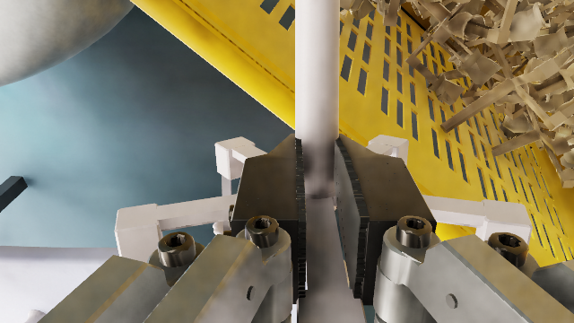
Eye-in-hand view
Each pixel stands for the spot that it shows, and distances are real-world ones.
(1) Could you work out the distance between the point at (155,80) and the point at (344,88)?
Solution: 20.2 inches
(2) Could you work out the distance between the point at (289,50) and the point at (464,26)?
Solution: 7.7 inches
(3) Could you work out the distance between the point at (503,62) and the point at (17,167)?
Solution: 38.5 inches
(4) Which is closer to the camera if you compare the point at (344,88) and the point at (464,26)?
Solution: the point at (344,88)
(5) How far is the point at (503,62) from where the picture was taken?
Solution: 15.7 inches
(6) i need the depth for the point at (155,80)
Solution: 29.6 inches
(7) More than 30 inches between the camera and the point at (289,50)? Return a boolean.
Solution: false
